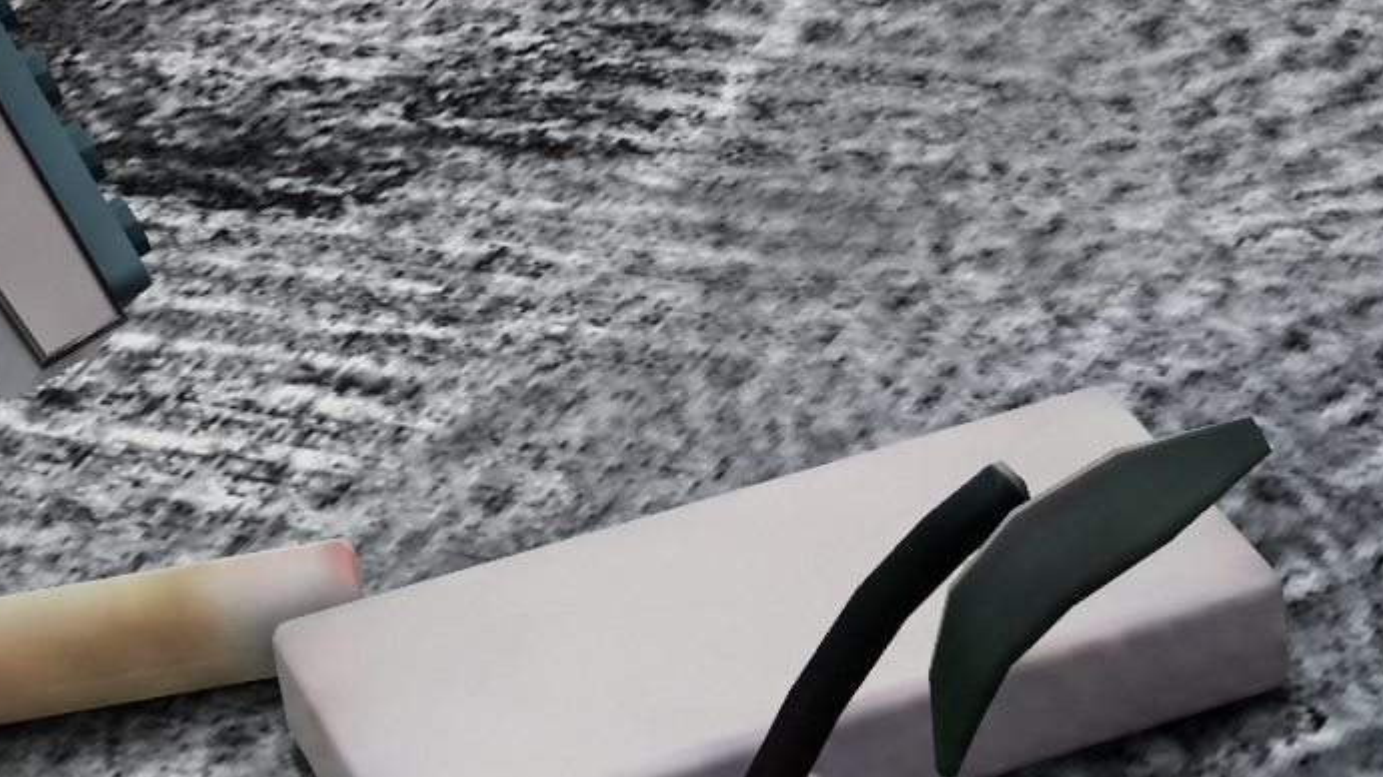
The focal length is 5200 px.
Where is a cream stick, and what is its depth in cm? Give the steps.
Pixel: (79, 635)
Edge pixels: (102, 578), (123, 702)
Span in pixels = sqrt((123 - 102)^2 + (702 - 578)^2) = 126 px
Real span ≈ 1.3 cm
Depth = focal length * real span / span in pixels = 5200 * 1.3 / 126 = 53.7 cm
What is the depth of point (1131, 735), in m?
0.51
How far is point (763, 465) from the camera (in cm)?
55.5
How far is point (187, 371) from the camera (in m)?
0.59
